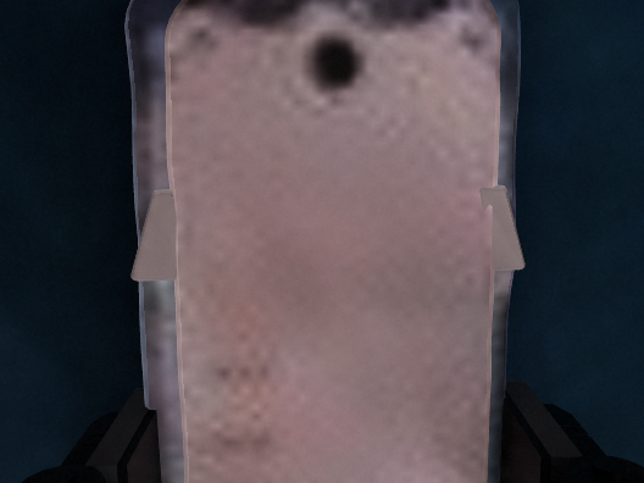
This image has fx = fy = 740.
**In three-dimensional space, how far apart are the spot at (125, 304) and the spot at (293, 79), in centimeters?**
Roughly 7.0 cm in a straight line.

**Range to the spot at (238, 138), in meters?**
Around 0.126 m.

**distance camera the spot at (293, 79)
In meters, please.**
Roughly 0.124 m from the viewpoint.

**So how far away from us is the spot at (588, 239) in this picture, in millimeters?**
About 162 mm from the camera.

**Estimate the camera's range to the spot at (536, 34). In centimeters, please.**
Its depth is about 15.5 cm.

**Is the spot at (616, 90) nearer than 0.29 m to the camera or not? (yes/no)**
Yes

